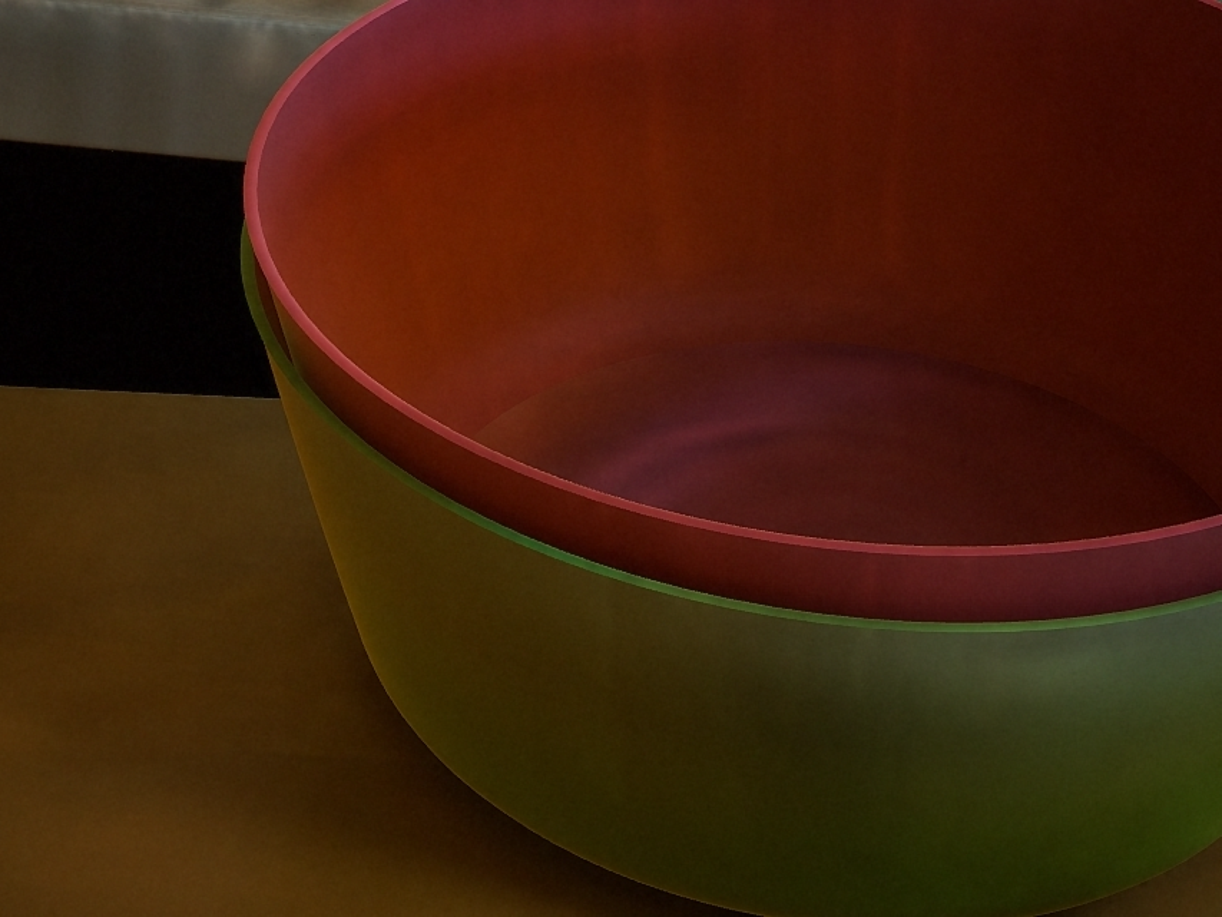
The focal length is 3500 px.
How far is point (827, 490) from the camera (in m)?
0.372
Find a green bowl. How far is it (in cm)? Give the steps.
Pixel: (732, 794)
Endpoints: (313, 502), (1211, 843)
Size in pixels = sqrt((1211 - 313)^2 + (843 - 502)^2) = 961 px
Actual size ≈ 8.9 cm
Depth = focal length * actual size / size in pixels = 3500 * 8.9 / 961 = 32.4 cm
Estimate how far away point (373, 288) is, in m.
0.367
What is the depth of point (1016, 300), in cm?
39.3
